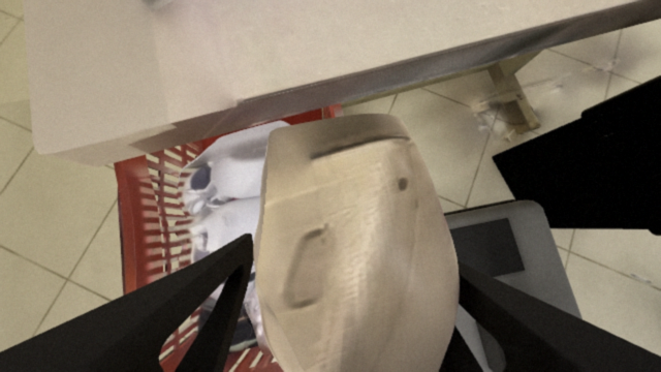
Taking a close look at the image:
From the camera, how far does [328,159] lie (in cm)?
6.7

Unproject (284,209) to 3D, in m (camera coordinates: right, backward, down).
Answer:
(-0.013, -0.067, 0.007)

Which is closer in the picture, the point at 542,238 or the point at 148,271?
the point at 148,271

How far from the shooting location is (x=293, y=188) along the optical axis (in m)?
0.07

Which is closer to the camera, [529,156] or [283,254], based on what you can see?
[283,254]

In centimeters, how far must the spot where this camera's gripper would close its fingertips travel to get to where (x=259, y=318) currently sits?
38.7

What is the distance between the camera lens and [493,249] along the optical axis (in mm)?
648

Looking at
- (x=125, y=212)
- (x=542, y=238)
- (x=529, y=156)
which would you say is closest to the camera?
(x=125, y=212)

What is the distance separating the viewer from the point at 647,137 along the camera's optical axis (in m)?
0.48

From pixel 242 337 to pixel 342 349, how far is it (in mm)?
439

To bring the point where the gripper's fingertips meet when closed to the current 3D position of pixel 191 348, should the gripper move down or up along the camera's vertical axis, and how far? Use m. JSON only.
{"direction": "down", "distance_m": 0.030}

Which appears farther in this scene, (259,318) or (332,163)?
(259,318)

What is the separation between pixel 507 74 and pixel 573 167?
0.47 m

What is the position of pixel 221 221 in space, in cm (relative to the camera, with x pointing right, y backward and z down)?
(-19.2, -40.2, 6.3)

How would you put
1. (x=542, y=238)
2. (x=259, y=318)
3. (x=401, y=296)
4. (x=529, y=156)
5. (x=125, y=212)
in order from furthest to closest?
1. (x=529, y=156)
2. (x=542, y=238)
3. (x=259, y=318)
4. (x=125, y=212)
5. (x=401, y=296)

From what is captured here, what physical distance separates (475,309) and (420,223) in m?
0.03

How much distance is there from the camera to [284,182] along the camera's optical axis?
0.07 meters

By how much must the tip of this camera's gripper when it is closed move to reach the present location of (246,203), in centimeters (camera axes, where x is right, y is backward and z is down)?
(-16.3, -32.6, 0.4)

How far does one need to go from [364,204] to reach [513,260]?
0.80 m

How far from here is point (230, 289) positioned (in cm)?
9.6

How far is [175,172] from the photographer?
468 mm

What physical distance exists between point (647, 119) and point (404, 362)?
0.77m

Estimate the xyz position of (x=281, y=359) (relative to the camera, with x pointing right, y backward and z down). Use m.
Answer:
(-0.016, -0.076, 0.058)

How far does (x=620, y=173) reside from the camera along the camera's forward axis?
1.756ft

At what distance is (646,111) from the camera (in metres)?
0.47

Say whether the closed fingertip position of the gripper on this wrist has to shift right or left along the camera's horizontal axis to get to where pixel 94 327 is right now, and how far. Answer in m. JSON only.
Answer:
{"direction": "left", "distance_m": 0.049}

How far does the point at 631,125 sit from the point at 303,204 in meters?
0.80
